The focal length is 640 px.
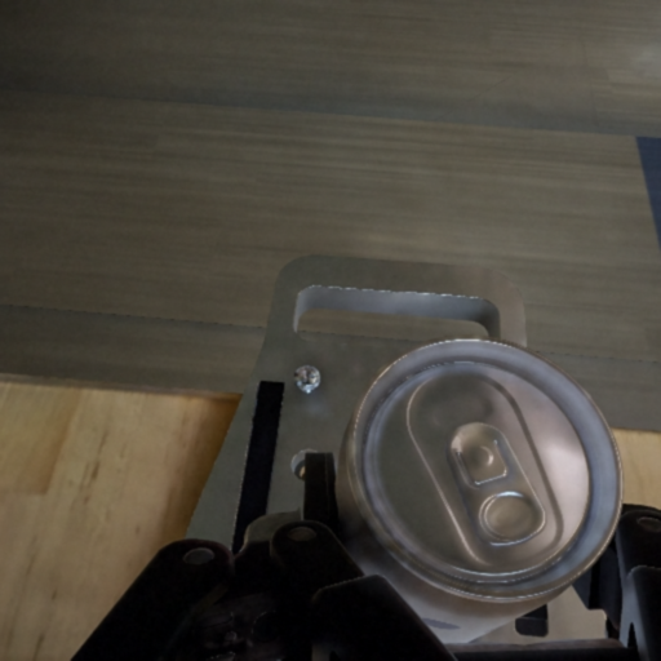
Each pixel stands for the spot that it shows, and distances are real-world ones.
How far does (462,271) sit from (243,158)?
1.19 m

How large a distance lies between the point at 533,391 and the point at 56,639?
0.739 feet

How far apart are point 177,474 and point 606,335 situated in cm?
107.9

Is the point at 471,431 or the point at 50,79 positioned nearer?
the point at 471,431

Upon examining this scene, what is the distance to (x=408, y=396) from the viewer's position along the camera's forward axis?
0.13 meters

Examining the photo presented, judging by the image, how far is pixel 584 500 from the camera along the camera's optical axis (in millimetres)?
118

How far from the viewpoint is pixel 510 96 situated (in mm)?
1554

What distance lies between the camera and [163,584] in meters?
0.10

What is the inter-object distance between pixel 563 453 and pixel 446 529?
0.03 metres

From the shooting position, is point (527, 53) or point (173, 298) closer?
point (173, 298)

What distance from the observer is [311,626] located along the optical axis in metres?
0.10

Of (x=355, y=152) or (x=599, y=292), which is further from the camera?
(x=355, y=152)

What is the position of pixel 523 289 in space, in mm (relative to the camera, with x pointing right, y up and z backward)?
(376, 79, -1249)

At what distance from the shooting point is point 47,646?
0.25 m

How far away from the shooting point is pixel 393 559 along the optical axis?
113mm

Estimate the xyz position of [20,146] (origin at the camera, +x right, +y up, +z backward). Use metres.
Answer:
(-0.701, 0.415, -1.446)

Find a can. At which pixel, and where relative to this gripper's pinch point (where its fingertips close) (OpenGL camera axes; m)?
[427, 438], offset (-0.008, 0.018, 0.047)

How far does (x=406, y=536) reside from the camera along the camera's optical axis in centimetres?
11.3
